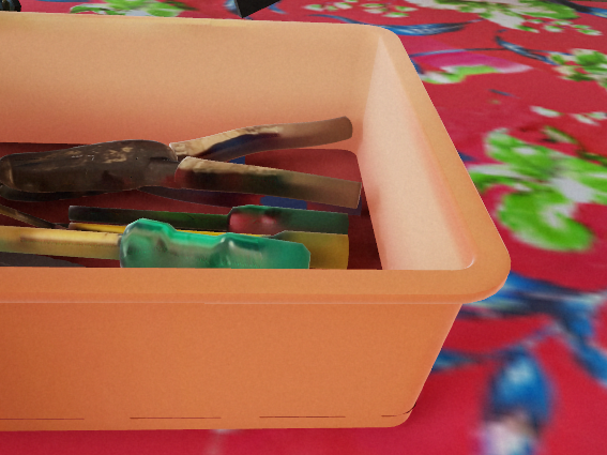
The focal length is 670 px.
Q1. Which one is less deep in the scene, the point at <184, 260> or the point at <50, 205>? Use a full sentence.
A1. Comparing how far the point at <184, 260> and the point at <50, 205> are from the camera, the nearer is the point at <184, 260>.

Q2. In this photo, does the point at <74, 21> lie less than 9 in from the point the shot was taken from?
A2. No.

Q3. What's the distance between the point at <184, 260> and the point at <392, 48>? Roughly is fine. Use a full sentence.
A3. The estimated distance from the point at <392, 48> to the point at <184, 260> is 5 in.

